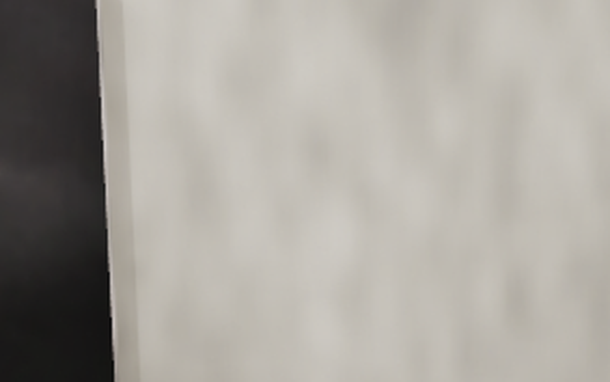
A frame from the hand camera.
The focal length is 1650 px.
Prompt: What depth does the camera see the grey sanding block at (470, 298) at (centimetres)?
Response: 13.7

Prompt: How far from the camera would you say the spot at pixel (425, 238) is (centimetres)?
Response: 13.6

Prompt: How far into the scene is the spot at pixel (333, 348), counting from the camera (centimetres)?
Response: 13.9

Prompt: What's the depth of the spot at pixel (214, 128) in this frame (centimetres)?
Response: 13.6

Prompt: What depth would a depth sensor at the camera report for the spot at pixel (322, 106) (centimetres)?
Response: 13.5

Prompt: Using depth, how far is the grey sanding block at (470, 298) from the spot at pixel (214, 128) (centimetres)?
Response: 2.5

Prompt: Could you estimate how far the spot at pixel (326, 169) is from the camera (centimetres)?
Response: 13.6

